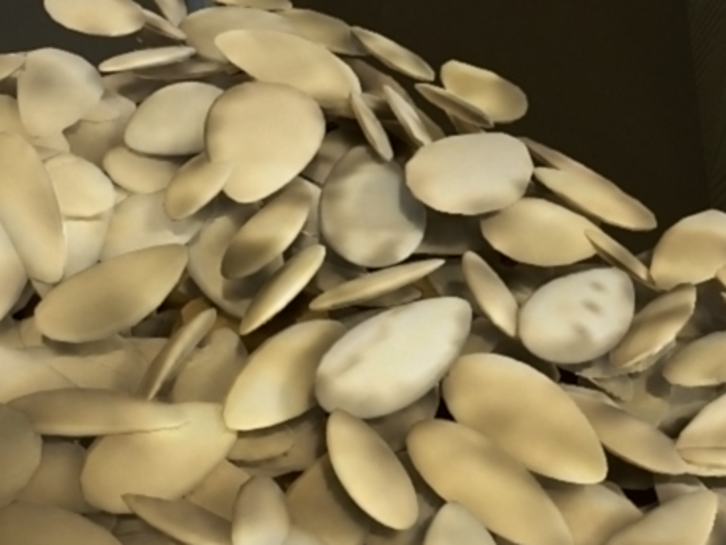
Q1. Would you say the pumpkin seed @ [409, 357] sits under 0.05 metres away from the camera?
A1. No.

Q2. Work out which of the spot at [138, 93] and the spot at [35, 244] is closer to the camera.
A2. The spot at [35, 244], by the look of it.

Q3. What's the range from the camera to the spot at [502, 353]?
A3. That's 0.138 metres.

